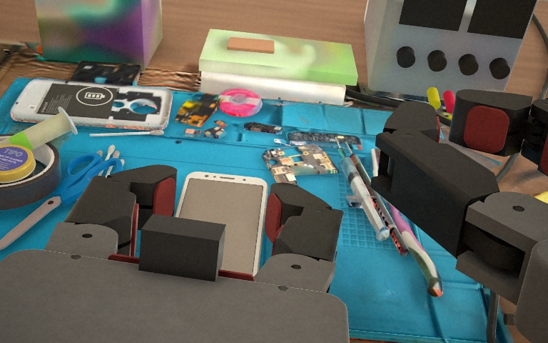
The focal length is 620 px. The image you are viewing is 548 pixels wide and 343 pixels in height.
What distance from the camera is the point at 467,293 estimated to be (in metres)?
0.482

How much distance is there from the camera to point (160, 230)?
31.1 cm

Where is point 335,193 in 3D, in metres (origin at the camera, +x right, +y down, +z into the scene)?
(0.056, 0.020, 0.565)

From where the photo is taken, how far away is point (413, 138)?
1.292ft

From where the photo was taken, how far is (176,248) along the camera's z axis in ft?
1.021

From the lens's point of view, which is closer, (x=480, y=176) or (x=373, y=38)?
(x=480, y=176)

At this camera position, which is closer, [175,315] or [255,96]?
[175,315]

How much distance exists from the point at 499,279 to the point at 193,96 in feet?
1.399

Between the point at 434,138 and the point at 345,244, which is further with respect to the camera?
the point at 345,244

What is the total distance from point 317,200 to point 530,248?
0.618 feet

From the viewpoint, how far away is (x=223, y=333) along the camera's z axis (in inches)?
10.68

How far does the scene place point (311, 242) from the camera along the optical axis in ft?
1.257

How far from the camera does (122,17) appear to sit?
0.677 meters

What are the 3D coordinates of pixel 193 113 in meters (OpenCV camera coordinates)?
(-0.084, -0.061, 0.642)

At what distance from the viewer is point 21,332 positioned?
253 millimetres

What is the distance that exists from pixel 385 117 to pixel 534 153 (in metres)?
0.239

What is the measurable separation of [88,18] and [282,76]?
0.734 feet
